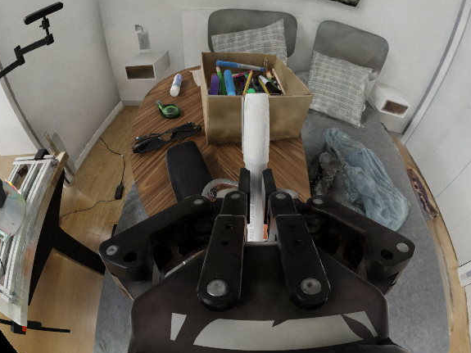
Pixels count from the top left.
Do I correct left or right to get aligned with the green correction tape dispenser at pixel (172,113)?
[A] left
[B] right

A

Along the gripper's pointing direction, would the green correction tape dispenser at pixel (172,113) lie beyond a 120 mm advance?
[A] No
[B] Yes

B

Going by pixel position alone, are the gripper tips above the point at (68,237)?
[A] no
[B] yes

B

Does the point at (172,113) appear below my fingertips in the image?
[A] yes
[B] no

B

